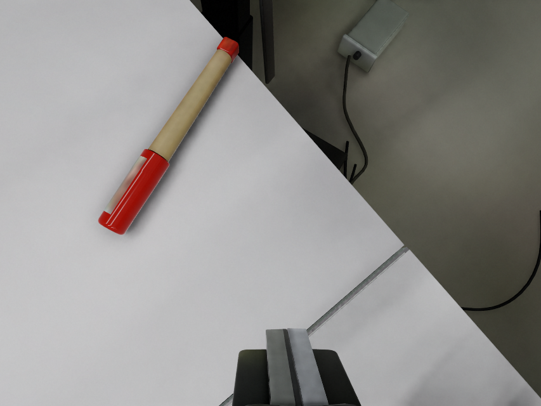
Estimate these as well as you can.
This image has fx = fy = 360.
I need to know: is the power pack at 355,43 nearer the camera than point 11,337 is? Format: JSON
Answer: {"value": false}
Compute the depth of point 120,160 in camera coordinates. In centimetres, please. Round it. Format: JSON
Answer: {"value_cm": 21}
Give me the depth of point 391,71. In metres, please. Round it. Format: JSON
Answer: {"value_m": 1.06}
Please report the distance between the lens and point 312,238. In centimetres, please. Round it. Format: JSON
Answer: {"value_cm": 21}
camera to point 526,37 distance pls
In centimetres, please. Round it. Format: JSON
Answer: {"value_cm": 111}
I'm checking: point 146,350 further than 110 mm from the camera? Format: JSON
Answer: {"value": true}
